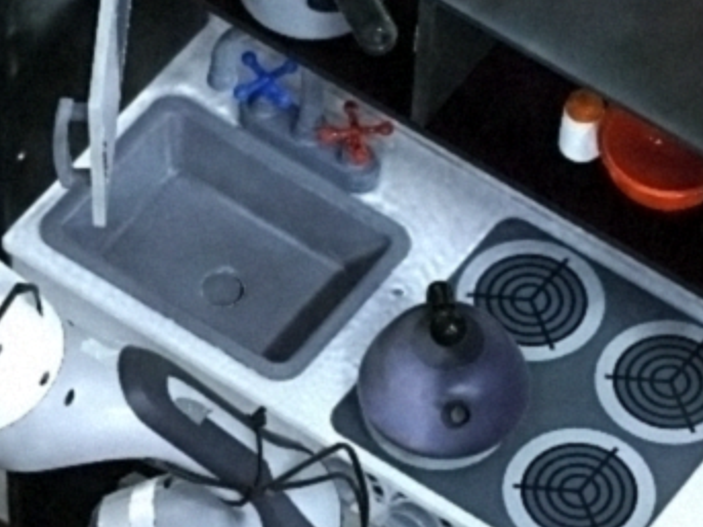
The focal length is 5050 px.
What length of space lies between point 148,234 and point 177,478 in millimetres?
599

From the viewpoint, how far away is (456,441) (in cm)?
385.5

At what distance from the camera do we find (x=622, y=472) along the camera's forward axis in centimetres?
389.2

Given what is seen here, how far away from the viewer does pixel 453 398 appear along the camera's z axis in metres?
3.838

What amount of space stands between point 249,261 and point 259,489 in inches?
26.20

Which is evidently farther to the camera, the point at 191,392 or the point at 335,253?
the point at 335,253

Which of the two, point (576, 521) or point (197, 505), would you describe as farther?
point (576, 521)

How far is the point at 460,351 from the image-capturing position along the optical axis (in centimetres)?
384.7

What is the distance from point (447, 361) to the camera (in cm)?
384.2

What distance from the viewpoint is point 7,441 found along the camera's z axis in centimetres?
334.2

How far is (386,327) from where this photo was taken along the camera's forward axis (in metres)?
3.890

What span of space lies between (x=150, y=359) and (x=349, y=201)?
66.7 centimetres

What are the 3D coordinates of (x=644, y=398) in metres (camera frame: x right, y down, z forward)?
(0.229, 0.106, 3.934)

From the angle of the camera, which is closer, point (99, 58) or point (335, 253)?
point (99, 58)

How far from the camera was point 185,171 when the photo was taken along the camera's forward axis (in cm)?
413.6

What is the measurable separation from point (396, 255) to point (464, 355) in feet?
0.606

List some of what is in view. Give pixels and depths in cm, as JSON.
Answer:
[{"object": "sink basin", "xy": [263, 251], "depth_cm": 409.5}, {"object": "kettle", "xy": [417, 427], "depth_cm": 385.2}]

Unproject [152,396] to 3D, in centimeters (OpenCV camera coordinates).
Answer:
(-13.3, 8.9, 337.7)
